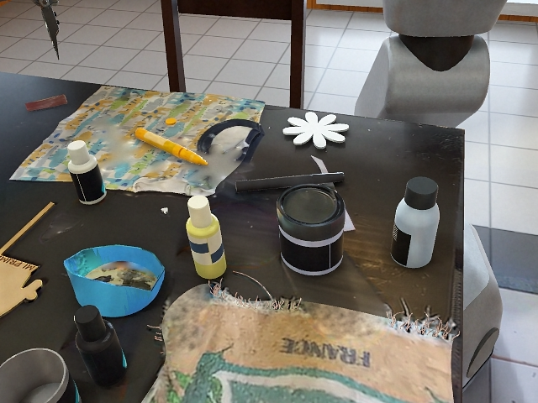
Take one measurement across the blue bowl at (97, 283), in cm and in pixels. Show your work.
Actual size ~ 9.3 cm
Opposite edges: (73, 286), (163, 273)
Size in pixels = sqrt((163 - 73)**2 + (286 - 273)**2) = 91 px
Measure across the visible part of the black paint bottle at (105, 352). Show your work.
Actual size ~ 3.3 cm
Opposite edges: (84, 363), (120, 346)
Size in pixels = sqrt((120 - 84)**2 + (363 - 346)**2) = 40 px
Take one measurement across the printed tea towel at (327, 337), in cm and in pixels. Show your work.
Actual size ~ 28.3 cm
Opposite edges: (163, 337), (453, 337)
Size in pixels = 453 - 163 = 290 px
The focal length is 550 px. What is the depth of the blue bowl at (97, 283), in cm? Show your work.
Depth = focal length * actual size / size in pixels = 550 * 9.3 / 91 = 56.2 cm
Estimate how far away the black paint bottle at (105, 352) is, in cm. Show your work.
Depth = focal length * actual size / size in pixels = 550 * 3.3 / 40 = 45.4 cm
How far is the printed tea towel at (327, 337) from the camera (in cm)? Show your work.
Depth = focal length * actual size / size in pixels = 550 * 28.3 / 290 = 53.7 cm
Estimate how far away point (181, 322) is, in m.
0.55
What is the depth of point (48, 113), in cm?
89.3
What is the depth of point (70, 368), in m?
0.52
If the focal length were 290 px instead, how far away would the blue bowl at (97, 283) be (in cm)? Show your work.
Depth = focal length * actual size / size in pixels = 290 * 9.3 / 91 = 29.6 cm
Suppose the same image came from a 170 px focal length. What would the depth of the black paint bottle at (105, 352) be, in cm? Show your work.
Depth = focal length * actual size / size in pixels = 170 * 3.3 / 40 = 14.0 cm
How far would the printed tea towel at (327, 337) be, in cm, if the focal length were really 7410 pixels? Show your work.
Depth = focal length * actual size / size in pixels = 7410 * 28.3 / 290 = 723.1 cm
